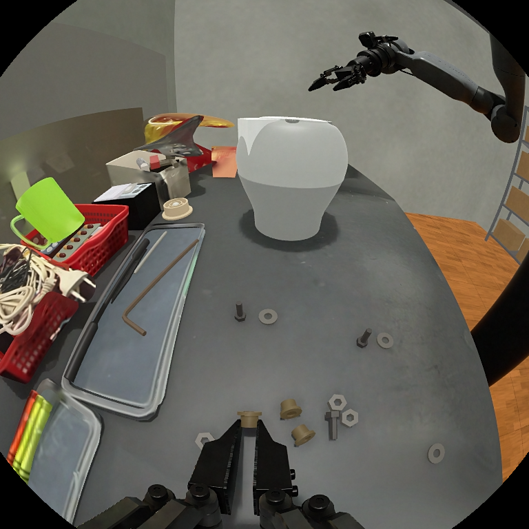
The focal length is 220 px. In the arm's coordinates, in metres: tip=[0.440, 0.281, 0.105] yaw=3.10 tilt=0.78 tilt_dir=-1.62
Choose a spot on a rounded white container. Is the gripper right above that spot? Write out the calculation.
Rounded white container: pixel (288, 144)
Spot straight below the gripper: (251, 424)
Gap right in the image ≈ 0.031 m
Gap up in the image ≈ 0.190 m
Image right, in the arm's axes = (cos(yaw), sin(yaw)) = (cos(3.10), sin(3.10)) = (-0.999, 0.042)
Image up, in the arm's axes = (-sin(yaw), cos(yaw)) = (-0.042, -0.999)
Move = gap right × image right + gap up × image up = 0.031 × (-0.999, 0.042) + 0.190 × (-0.042, -0.999) = (-0.039, -0.189) m
New position = tip + move = (0.440, 0.281) + (-0.039, -0.189) = (0.401, 0.092) m
Distance to move = √((-0.039)² + (-0.189)²) = 0.193 m
Lined up (within 0.02 m)? 0.193 ≥ 0.02, so no
